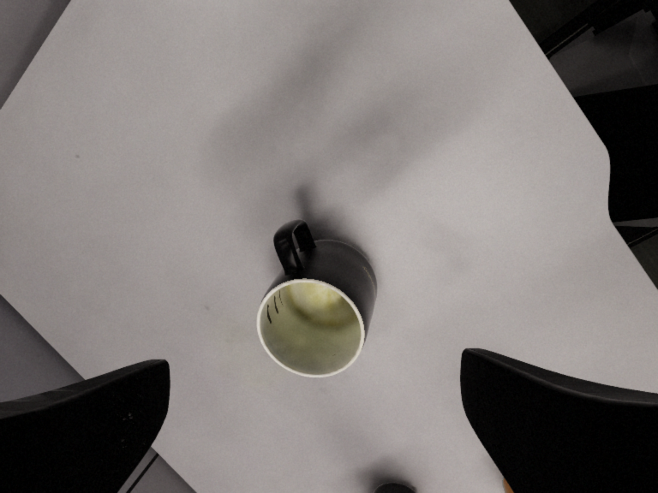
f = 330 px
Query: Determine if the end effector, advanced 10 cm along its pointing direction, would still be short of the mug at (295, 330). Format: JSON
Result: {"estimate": true}
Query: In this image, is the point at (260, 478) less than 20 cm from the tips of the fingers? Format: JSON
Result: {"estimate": false}
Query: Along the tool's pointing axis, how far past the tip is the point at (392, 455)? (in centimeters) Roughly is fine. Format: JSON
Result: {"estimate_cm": 25}
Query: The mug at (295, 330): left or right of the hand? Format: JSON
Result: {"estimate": "left"}
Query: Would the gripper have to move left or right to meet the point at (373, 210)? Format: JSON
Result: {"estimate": "right"}
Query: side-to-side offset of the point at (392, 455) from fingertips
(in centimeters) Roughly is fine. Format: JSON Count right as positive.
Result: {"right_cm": 8}
